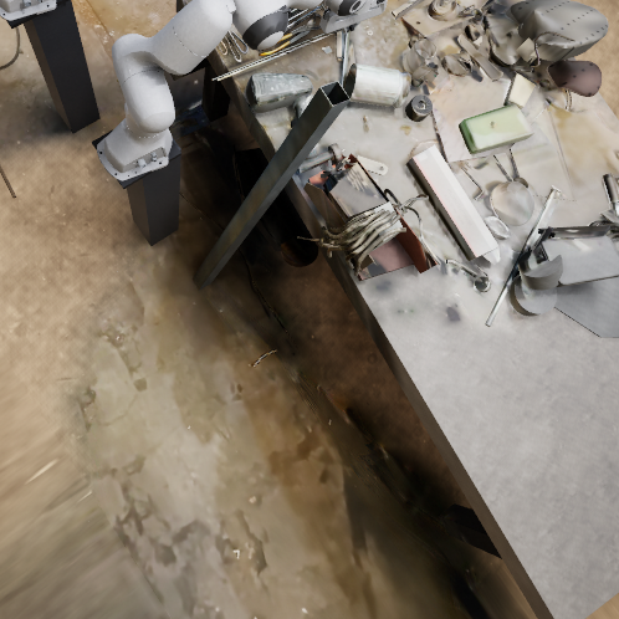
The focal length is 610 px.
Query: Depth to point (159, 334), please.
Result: 2.50 m
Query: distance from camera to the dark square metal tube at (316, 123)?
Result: 1.49 m
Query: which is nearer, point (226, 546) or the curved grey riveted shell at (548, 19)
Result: the curved grey riveted shell at (548, 19)
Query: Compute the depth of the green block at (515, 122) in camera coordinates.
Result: 1.92 m
